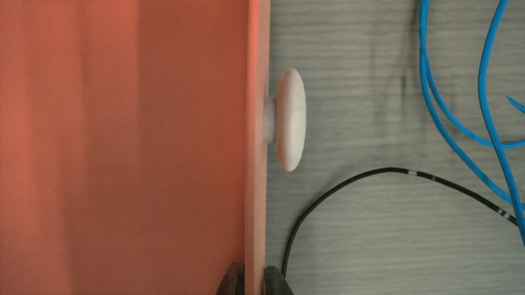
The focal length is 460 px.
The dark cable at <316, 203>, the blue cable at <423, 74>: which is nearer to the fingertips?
dark cable
